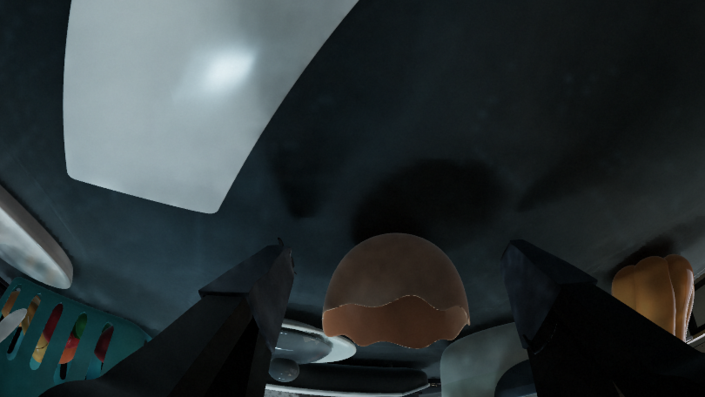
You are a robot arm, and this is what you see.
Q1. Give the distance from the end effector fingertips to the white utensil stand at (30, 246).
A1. 20.4 cm.

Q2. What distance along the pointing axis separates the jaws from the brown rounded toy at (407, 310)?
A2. 0.6 cm.

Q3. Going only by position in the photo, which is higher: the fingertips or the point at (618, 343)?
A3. The fingertips.

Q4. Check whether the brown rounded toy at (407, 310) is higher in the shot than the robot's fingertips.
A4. No.

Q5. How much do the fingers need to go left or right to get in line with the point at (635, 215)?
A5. 9.4 cm to the right.

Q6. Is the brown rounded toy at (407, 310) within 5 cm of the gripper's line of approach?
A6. Yes.

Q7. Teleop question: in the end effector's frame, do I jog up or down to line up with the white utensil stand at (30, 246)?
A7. Down.

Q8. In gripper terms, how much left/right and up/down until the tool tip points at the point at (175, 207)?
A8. 7.2 cm to the left / 1.4 cm up.

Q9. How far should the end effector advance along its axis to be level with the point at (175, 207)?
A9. 0.6 cm.

